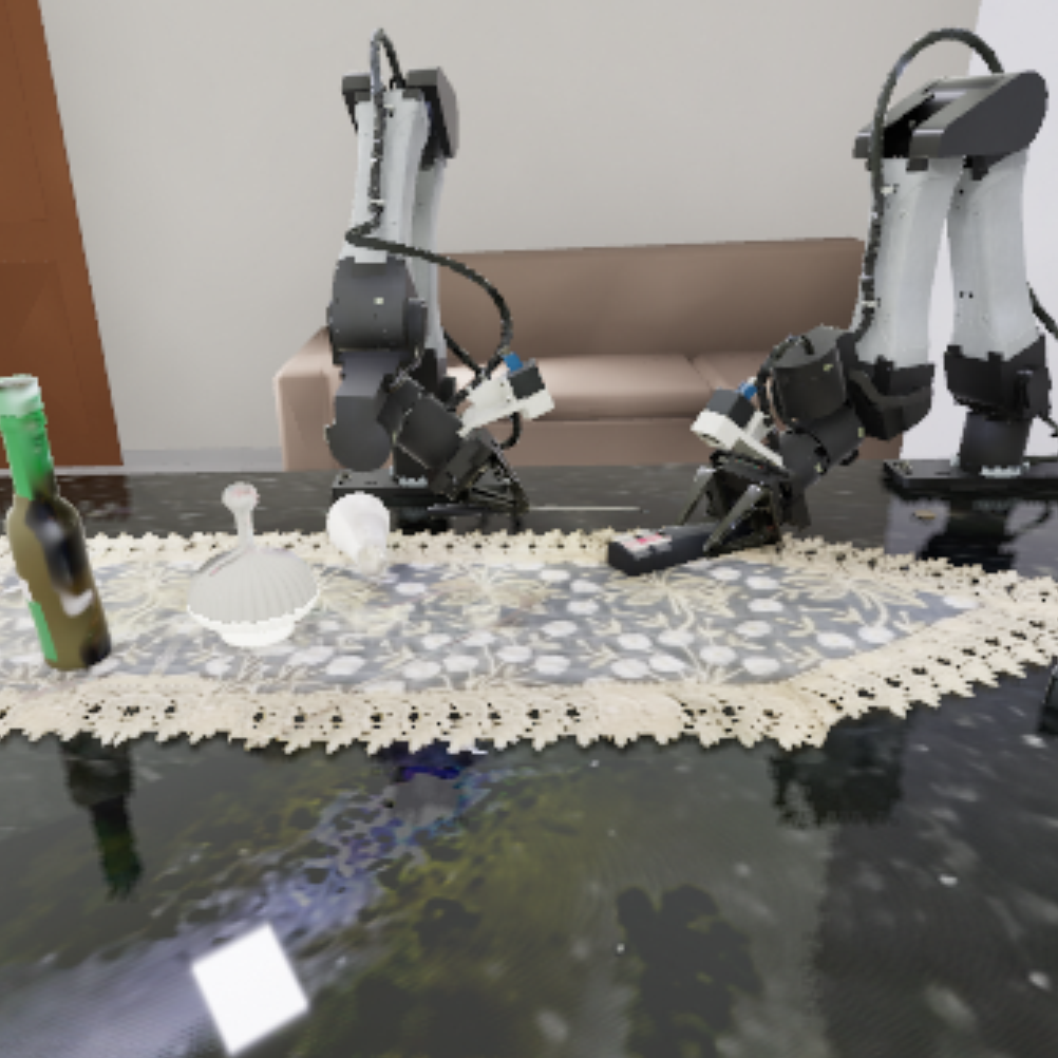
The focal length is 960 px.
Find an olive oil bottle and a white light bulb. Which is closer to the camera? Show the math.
Olive oil bottle: at (42, 543), depth ≈ 68.7 cm
White light bulb: at (365, 524), depth ≈ 88.4 cm
Depths: 68.7 < 88.4
Closer to the camera: olive oil bottle
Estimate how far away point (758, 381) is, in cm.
84.7
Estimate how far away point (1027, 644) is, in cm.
71.0
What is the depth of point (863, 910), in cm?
48.3
